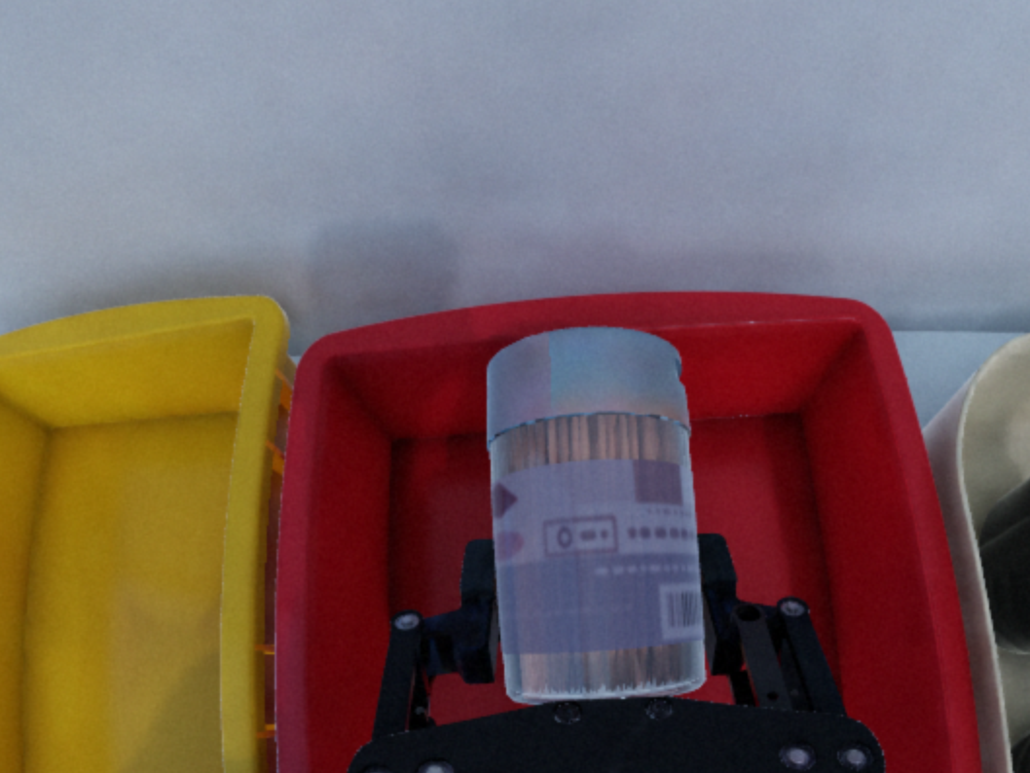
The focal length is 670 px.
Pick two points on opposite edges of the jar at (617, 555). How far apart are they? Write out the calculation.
True size: about 4.5 cm
Opposite edges: (494, 564), (698, 550)
Apparent size = sqrt((698 - 494)^2 + (564 - 550)^2) = 204 px
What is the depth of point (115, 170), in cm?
15.3
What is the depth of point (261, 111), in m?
0.147
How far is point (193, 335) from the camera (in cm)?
19.2
